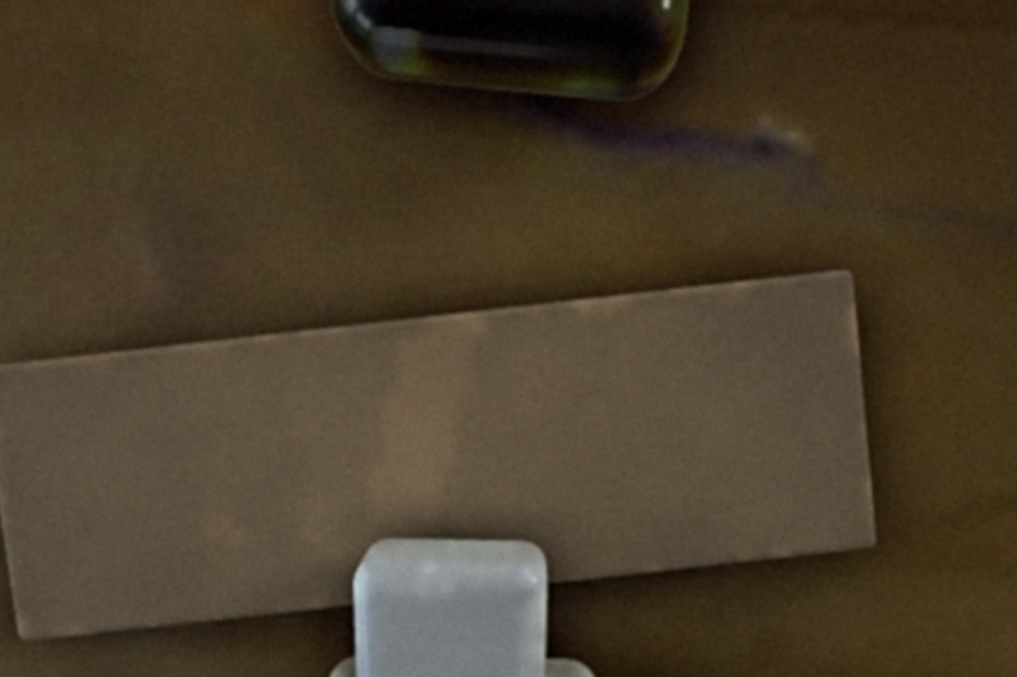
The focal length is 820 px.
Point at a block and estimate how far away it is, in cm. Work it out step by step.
Pixel: (642, 395)
Endpoints: (0, 503), (864, 408)
Size in pixels = sqrt((864 - 0)^2 + (503 - 408)^2) = 869 px
Actual size: about 7.4 cm
Depth = focal length * actual size / size in pixels = 820 * 7.4 / 869 = 7.0 cm
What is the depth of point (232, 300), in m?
0.08
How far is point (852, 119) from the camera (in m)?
0.08
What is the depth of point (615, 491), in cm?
7.1
